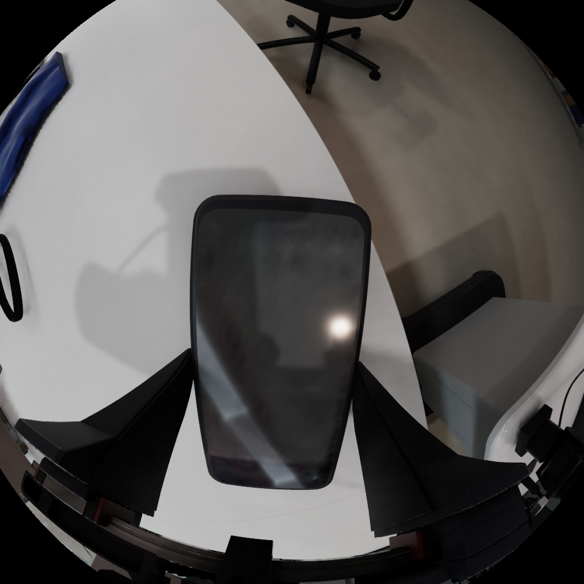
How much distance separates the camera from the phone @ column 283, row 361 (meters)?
~0.096 meters
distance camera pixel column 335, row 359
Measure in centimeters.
~9.7 centimeters
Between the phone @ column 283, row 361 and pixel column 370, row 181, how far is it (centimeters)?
~95.4 centimeters
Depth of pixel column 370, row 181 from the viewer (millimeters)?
~853 millimeters
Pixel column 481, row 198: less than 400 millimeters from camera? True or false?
false
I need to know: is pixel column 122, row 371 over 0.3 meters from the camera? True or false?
false
